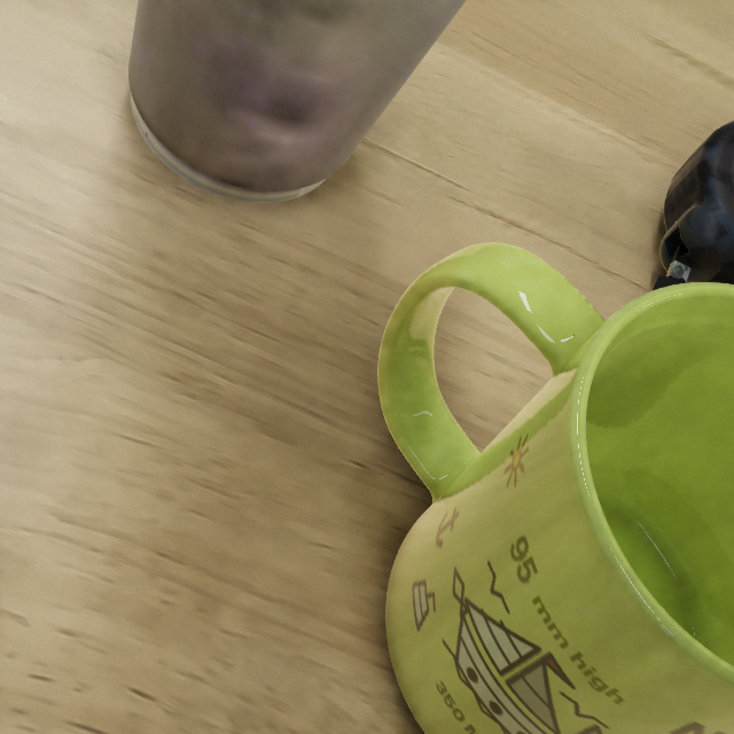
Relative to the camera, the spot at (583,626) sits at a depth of 22.7 centimetres.
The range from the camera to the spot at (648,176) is 40.5 centimetres.
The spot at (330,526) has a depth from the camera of 30.7 centimetres.
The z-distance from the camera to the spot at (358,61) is 29.0 centimetres.
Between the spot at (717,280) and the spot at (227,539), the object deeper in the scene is the spot at (717,280).
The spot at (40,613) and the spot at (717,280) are 20.9 centimetres apart.
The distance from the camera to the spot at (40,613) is 27.3 centimetres.
